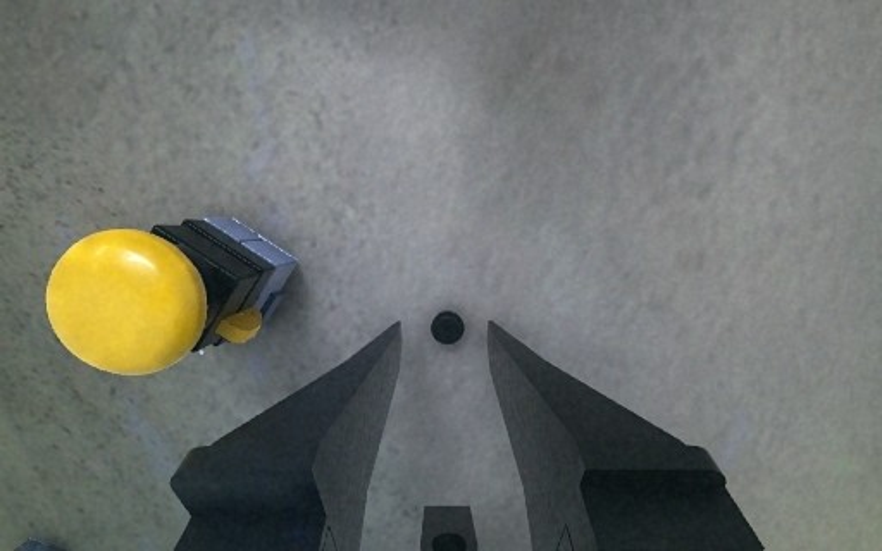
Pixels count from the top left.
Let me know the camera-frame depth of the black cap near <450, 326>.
approximately 159mm
